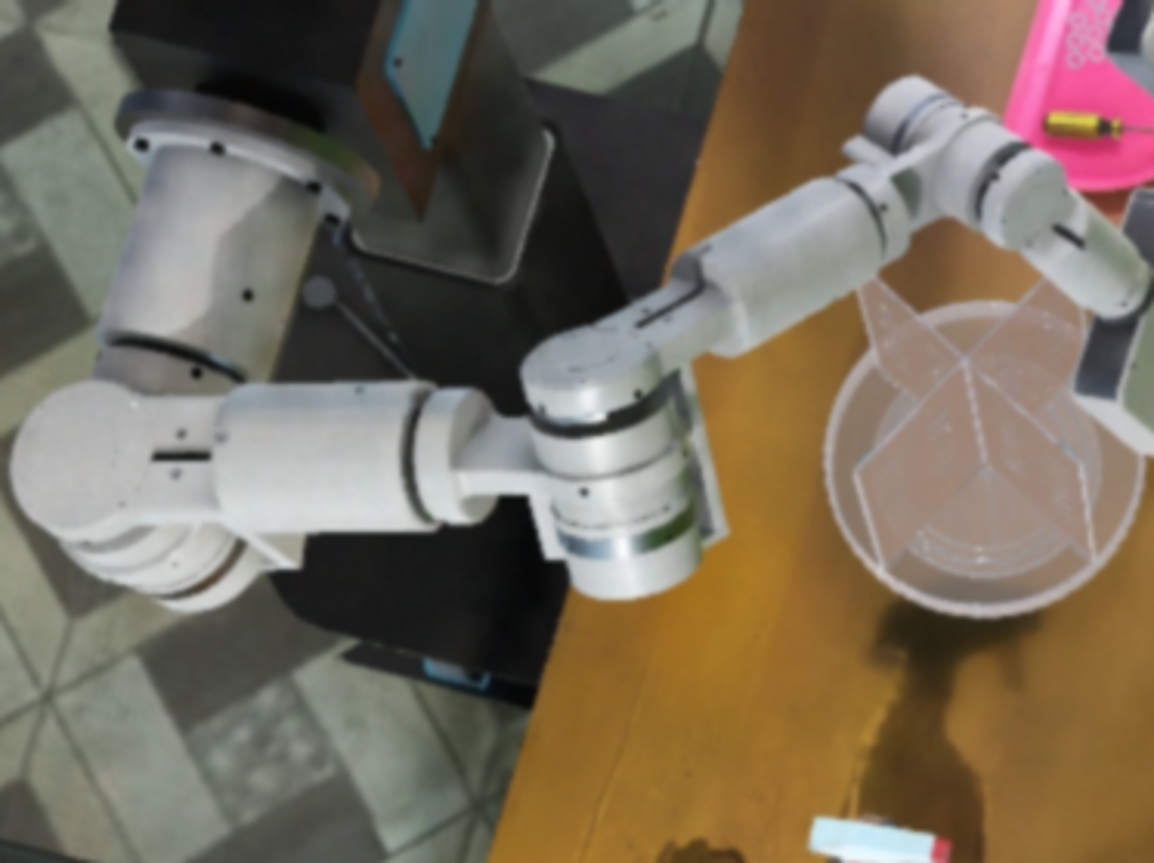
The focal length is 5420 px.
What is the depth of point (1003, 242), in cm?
345.7
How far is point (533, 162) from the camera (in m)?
4.119
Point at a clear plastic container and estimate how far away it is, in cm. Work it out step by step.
Pixel: (1003, 462)
Opposite edges: (980, 300), (986, 615)
Span in the image = √((986 - 980)² + (615 - 300)²) = 315 px
True span ≈ 23.3 cm
Depth = focal length · true span / span in the image = 5420 · 23.3 / 315 = 400.9 cm
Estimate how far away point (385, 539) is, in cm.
463.0
